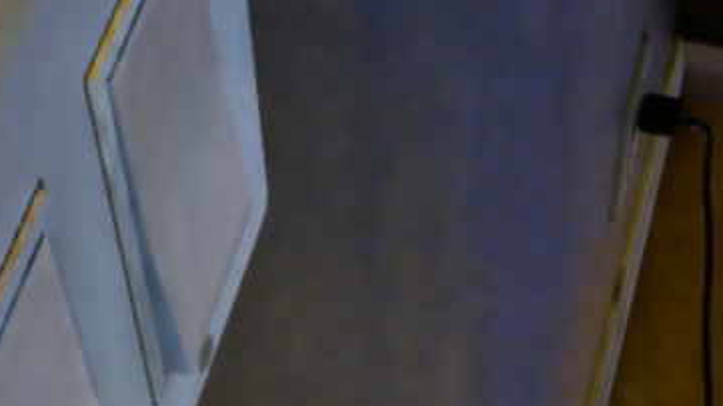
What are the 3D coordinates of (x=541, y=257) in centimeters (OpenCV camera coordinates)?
(7.4, 2.2, 86.8)

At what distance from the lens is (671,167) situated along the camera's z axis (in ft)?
5.500

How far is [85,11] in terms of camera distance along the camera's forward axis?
0.205 meters

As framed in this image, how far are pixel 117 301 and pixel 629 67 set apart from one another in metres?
0.977

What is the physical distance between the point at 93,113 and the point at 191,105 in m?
0.031

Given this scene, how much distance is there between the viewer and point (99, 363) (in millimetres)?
235

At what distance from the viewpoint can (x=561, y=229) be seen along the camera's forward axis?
943mm

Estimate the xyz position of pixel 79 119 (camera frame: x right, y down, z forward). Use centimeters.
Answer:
(-2.8, -0.8, 21.0)

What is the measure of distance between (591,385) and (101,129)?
1.296 meters

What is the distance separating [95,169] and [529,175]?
1.748 feet

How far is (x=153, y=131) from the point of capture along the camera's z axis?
0.760 feet

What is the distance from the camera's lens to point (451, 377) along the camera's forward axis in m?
0.634

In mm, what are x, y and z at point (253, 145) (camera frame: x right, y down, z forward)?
(-15, -8, 287)

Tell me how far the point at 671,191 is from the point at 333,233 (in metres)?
1.294

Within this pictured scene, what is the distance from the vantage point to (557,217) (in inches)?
35.70

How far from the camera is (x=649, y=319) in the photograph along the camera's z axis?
1.597 metres

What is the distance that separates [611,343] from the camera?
1516 mm

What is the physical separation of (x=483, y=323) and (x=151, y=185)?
0.465m
